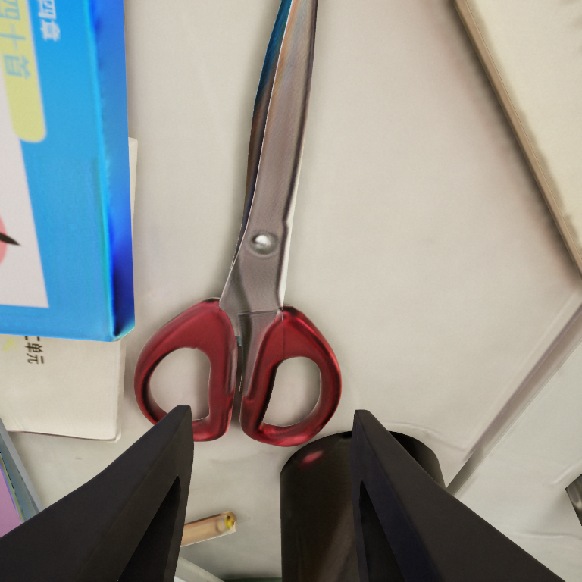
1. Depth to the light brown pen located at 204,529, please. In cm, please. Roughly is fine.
28 cm.
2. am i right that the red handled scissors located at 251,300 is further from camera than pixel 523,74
Yes.
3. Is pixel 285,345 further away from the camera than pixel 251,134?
Yes.
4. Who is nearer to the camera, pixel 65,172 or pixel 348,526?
Pixel 65,172.
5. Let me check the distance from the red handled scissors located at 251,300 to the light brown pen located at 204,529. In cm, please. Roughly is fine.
18 cm.
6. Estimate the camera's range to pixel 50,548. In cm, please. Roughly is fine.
6 cm.
